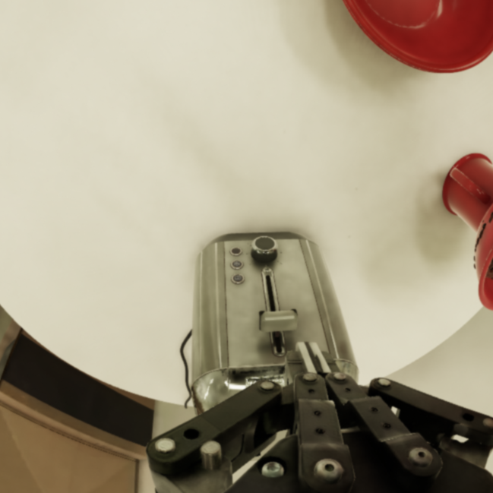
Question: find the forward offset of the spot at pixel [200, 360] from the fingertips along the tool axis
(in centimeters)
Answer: 6.9 cm

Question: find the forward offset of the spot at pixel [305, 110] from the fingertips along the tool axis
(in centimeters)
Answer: 13.0 cm

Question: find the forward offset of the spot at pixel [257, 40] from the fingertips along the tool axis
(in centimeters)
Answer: 9.5 cm

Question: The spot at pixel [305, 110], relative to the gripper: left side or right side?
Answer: right

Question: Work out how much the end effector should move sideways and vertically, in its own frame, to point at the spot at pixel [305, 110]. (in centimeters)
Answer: 2.3 cm to the right, 17.7 cm up

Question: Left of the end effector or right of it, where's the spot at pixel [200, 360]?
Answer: left

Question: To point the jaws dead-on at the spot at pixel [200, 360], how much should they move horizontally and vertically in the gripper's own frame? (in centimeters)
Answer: 7.0 cm to the left, 3.7 cm down

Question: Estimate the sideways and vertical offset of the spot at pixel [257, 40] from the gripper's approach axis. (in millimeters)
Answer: 23 mm to the left, 232 mm up

